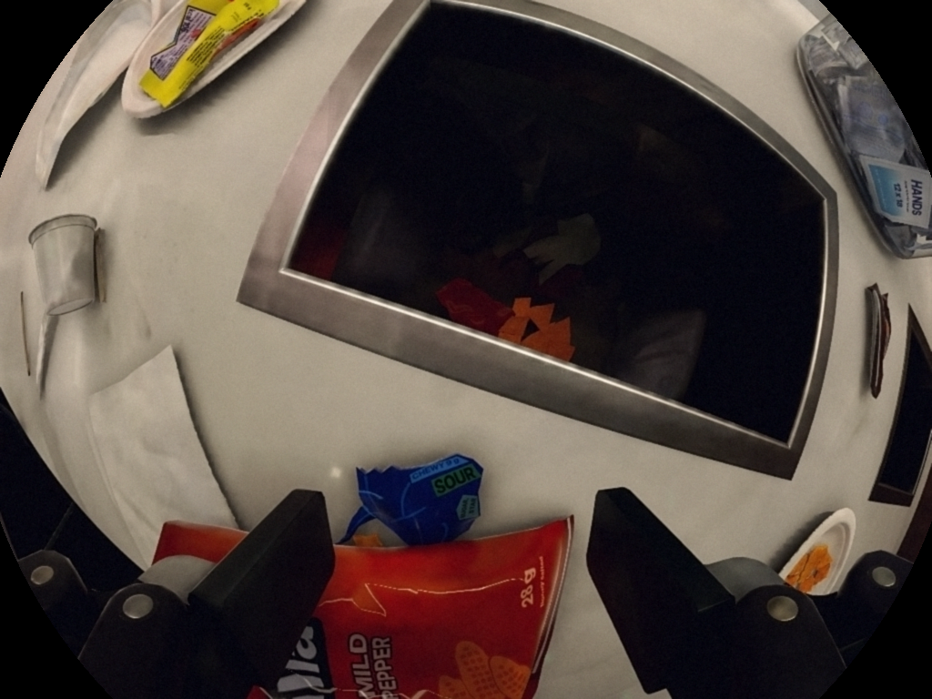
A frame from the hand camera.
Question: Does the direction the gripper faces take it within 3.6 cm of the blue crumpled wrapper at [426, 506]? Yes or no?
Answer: yes

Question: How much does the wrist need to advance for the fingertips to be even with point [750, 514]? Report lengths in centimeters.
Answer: Around 5.2 cm forward.

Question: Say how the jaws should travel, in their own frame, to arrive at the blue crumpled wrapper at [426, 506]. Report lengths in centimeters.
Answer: Shift 1.2 cm left, 1.7 cm down and 3.7 cm forward.

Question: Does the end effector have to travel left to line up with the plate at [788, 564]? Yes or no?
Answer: no

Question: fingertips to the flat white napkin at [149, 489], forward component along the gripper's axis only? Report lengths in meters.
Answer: 0.043 m in the pointing direction.

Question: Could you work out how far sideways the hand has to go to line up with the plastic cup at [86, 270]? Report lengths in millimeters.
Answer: Probably 203 mm left.

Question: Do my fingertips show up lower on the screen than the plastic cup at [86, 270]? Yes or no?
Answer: Yes.

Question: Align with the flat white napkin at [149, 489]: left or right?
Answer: Left.

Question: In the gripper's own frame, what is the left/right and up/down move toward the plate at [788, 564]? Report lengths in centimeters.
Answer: The alignment correction needed for the plate at [788, 564] in the gripper frame is 19.3 cm right and 9.3 cm down.

